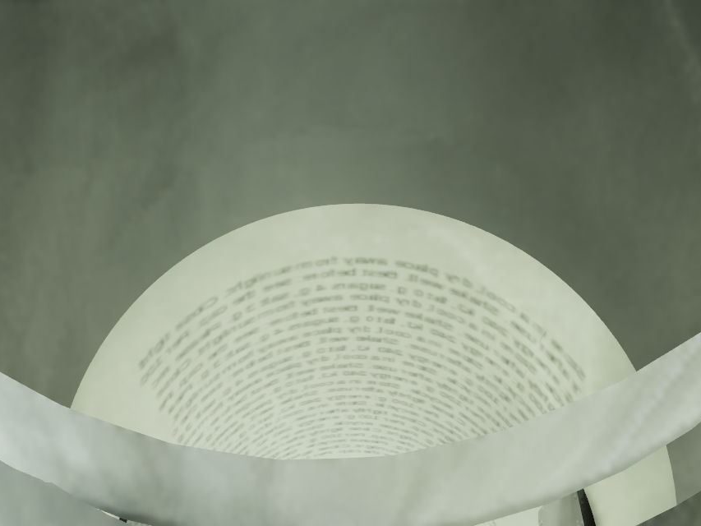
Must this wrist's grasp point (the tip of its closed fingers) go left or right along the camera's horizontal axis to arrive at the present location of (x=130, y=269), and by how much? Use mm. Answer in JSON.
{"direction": "left", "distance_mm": 21}

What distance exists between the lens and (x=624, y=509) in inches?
3.27

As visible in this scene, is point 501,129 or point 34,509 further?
point 501,129

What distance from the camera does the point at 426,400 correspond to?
0.408ft

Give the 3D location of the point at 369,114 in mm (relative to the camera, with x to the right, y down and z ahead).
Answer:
(2, -13, 72)

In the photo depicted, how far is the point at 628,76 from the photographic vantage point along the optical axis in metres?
0.053

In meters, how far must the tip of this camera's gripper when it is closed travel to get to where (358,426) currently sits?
0.030

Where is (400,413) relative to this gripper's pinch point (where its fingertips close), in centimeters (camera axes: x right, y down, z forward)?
(0.7, -0.2, 2.2)

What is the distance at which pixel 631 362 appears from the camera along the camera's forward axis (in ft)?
0.247

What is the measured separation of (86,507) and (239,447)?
10.9 cm

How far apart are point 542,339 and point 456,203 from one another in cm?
2.0

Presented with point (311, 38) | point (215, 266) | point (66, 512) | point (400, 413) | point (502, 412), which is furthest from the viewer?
point (400, 413)

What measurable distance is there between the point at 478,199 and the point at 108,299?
0.036 metres

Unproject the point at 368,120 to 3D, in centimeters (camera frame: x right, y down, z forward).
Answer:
(0.2, -1.3, 7.3)

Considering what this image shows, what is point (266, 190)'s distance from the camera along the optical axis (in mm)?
80

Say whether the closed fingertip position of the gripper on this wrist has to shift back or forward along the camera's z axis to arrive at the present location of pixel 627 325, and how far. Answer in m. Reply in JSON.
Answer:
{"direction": "back", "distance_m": 0.037}

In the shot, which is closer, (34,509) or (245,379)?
(34,509)

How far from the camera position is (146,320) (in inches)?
3.30

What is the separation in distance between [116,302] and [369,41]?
0.110 feet

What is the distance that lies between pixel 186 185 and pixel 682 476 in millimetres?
49

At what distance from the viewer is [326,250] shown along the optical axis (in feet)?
0.303

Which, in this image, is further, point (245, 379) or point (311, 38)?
point (245, 379)

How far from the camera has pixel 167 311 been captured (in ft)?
0.283

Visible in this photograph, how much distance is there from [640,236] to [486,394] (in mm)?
50

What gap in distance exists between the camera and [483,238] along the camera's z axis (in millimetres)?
85

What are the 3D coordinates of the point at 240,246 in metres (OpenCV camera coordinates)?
(-0.012, -0.002, 0.087)

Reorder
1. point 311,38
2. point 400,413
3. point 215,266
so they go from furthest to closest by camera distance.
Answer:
1. point 400,413
2. point 215,266
3. point 311,38
